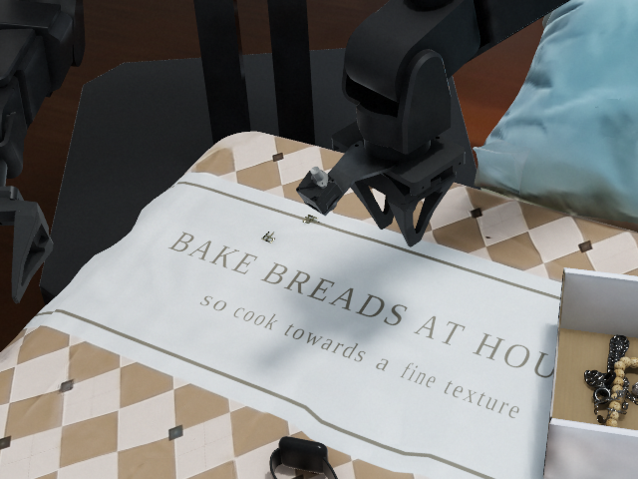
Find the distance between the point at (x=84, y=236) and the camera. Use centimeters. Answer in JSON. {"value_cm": 148.3}
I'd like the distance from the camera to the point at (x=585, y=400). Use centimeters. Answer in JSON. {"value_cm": 94.5}
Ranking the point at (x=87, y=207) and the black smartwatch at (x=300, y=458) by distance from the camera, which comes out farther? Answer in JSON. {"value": "point at (x=87, y=207)"}
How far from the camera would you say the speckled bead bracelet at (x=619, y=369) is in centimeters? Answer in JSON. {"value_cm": 95.0}
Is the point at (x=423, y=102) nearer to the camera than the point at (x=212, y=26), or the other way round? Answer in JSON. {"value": "point at (x=423, y=102)"}
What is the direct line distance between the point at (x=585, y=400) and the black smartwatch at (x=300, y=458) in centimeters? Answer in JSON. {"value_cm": 25.8}
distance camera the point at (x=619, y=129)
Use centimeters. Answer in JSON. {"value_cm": 107.6}
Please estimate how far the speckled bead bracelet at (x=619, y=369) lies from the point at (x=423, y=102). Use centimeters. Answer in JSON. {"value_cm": 30.4}
